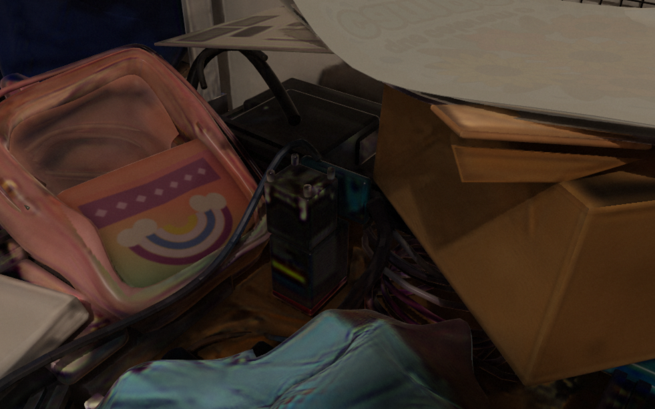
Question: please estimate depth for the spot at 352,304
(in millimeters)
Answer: 378 millimeters.

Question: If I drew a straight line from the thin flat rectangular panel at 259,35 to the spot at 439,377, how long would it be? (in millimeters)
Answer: 200 millimeters.

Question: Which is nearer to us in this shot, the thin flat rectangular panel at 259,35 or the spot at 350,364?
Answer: The spot at 350,364.

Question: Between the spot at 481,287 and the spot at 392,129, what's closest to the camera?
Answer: The spot at 481,287.

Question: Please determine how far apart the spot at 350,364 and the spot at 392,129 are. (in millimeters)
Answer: 166 millimeters.

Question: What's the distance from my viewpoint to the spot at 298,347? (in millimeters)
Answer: 310 millimeters.

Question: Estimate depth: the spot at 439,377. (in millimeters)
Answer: 281 millimeters.

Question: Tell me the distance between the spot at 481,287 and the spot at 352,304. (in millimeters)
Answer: 107 millimeters.

